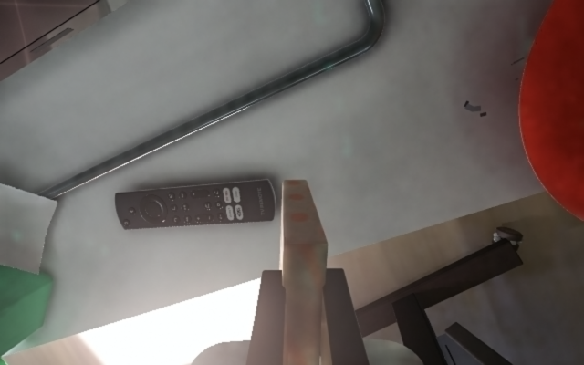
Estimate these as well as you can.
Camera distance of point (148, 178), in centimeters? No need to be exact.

30 centimeters

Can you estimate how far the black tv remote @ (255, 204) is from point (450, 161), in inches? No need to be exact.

7 inches

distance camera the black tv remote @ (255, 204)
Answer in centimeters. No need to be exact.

27 centimeters

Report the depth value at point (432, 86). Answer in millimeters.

237 millimeters

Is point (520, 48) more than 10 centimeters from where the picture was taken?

Yes

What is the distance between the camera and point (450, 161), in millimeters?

247 millimeters

